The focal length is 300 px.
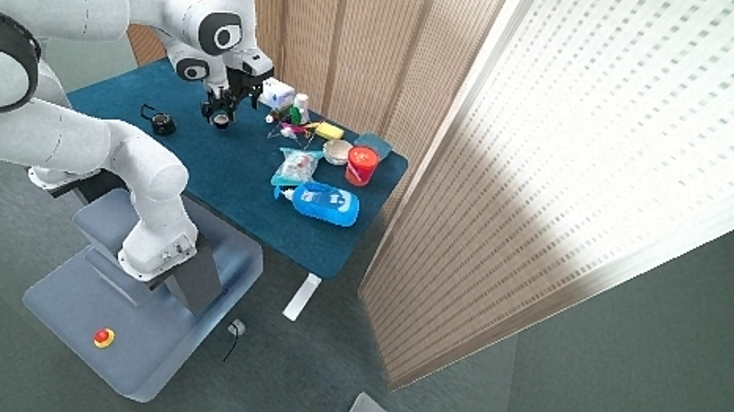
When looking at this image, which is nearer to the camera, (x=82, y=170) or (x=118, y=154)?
(x=82, y=170)

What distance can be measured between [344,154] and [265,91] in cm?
50.0

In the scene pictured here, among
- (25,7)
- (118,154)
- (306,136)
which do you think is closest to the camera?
(25,7)

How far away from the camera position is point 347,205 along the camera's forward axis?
105.1 cm

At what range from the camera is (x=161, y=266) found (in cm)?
78.2

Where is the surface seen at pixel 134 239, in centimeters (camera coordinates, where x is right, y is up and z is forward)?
(-63.7, -9.1, 73.0)

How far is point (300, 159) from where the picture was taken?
1.163 metres

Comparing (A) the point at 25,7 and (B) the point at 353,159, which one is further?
(B) the point at 353,159

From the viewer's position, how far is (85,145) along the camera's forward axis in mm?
444

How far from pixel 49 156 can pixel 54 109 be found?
0.077 m

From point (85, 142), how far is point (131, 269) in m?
0.460

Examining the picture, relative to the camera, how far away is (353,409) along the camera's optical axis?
133.3 centimetres

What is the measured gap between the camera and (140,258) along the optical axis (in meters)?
0.726

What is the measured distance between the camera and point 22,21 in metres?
0.307

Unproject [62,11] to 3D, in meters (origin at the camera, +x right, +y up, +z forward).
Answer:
(-0.409, 0.262, 0.334)

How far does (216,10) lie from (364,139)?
83.0 centimetres

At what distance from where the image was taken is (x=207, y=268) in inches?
39.11
